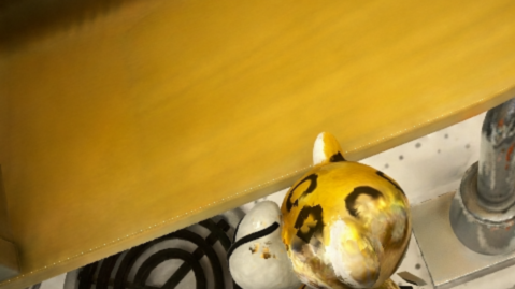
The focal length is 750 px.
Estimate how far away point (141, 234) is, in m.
0.22
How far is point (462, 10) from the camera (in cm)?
22.6
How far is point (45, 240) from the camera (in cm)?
22.2
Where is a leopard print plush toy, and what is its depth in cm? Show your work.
Pixel: (354, 203)
Edges: (228, 250), (391, 275)
Span in pixels = sqrt((391 - 228)^2 + (275 - 250)^2) = 165 px
Physical span: about 3.4 cm
Depth = focal length * physical span / span in pixels = 750 * 3.4 / 165 = 15.5 cm
